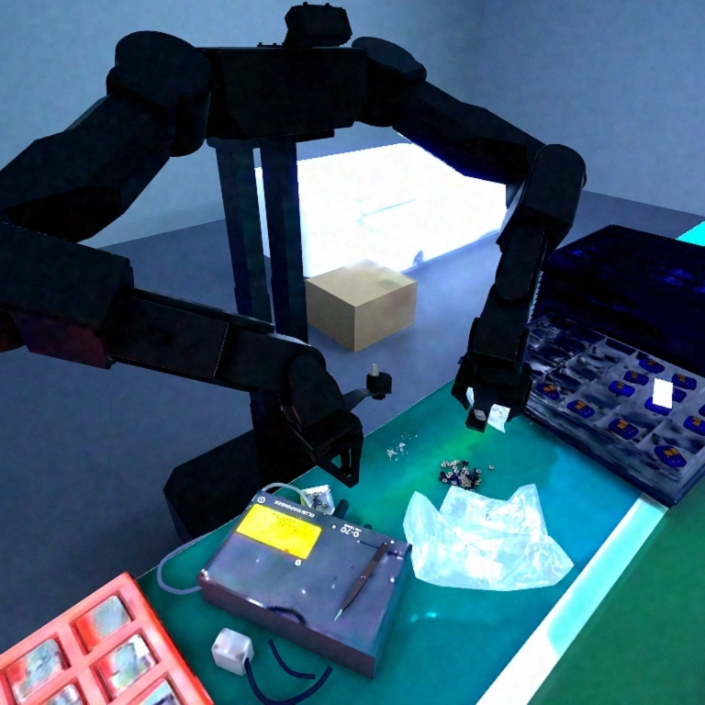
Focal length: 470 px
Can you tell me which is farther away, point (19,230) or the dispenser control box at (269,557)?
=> dispenser control box at (269,557)
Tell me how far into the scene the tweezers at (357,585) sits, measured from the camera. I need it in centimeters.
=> 57
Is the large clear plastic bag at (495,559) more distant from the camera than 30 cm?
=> Yes.
